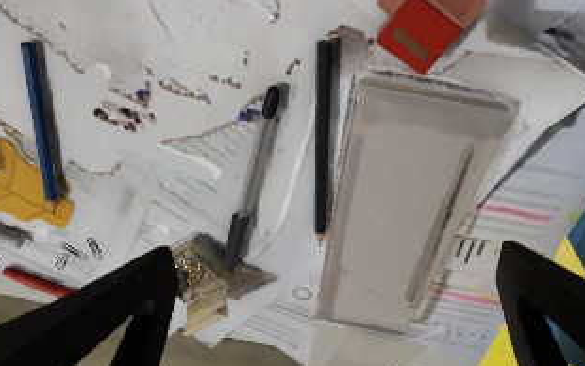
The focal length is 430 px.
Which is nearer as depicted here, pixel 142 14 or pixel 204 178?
pixel 142 14

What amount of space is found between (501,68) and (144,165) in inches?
8.43

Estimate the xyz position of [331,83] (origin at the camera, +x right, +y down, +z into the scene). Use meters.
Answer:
(0.021, -0.050, 0.217)

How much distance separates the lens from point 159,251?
0.115 meters

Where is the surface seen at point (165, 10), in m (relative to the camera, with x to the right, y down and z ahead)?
(-0.061, -0.085, 0.219)

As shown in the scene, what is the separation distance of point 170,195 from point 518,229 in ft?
0.728

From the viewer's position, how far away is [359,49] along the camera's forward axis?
0.208m

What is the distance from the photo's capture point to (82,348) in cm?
8.5

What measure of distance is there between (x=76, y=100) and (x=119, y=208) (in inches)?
3.21

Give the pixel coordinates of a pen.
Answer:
(265, 119)

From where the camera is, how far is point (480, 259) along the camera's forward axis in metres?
0.273

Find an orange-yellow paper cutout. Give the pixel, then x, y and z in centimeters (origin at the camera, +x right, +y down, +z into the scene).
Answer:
(6, 189), at (-19.4, 0.4, 32.3)

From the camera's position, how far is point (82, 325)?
8.5 centimetres

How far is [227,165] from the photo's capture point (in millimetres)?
271

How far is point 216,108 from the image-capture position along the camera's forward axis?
24.8cm

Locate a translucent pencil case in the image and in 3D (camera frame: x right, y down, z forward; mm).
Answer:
(391, 255), at (62, 44, 262)

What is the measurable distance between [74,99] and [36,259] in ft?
0.564

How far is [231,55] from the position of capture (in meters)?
0.226

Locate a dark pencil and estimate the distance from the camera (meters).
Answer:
[321, 182], 0.252 meters
